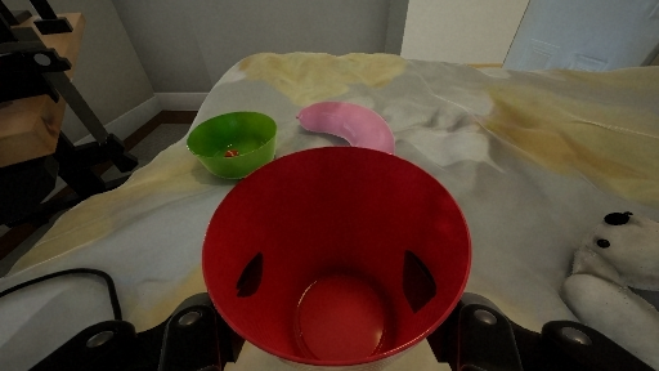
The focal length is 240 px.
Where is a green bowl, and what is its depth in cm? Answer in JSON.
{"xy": [227, 137], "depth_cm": 38.0}
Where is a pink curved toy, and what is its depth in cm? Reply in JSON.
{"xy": [371, 129], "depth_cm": 29.3}
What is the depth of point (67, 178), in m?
1.057
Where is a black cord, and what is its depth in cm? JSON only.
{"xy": [102, 275], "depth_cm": 20.5}
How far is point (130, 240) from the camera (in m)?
0.244
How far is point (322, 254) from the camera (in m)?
0.140
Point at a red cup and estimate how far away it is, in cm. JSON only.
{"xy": [328, 311], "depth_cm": 12.8}
